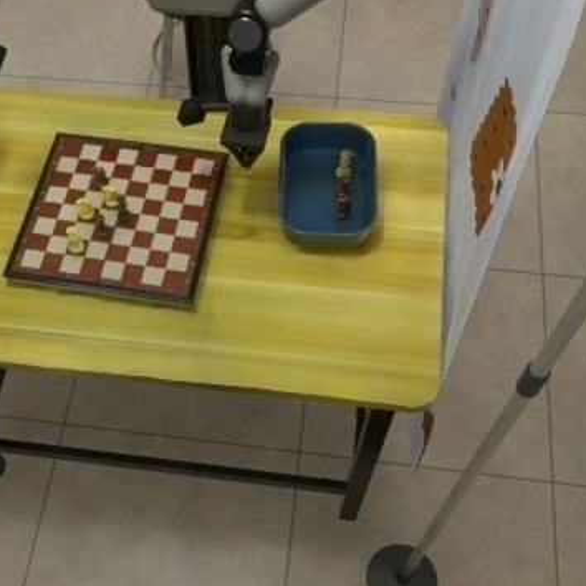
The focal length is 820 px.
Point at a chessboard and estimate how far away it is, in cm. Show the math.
Position in the image: (171, 222)
Edge pixels: (29, 203), (211, 230)
Apparent size = sqrt((211 - 29)^2 + (230 - 203)^2) = 184 px
Physical size ≈ 32.8 cm
Distance from the camera = focal length * physical size / apparent size = 820 * 32.8 / 184 = 146.2 cm
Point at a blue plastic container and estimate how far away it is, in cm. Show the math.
Position in the image: (297, 199)
Edge pixels: (278, 184), (377, 184)
Apparent size = 377 - 278 = 99 px
Physical size ≈ 16.7 cm
Distance from the camera = focal length * physical size / apparent size = 820 * 16.7 / 99 = 138.3 cm
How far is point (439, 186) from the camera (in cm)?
145.5
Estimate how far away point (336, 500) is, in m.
1.966
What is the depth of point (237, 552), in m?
1.921
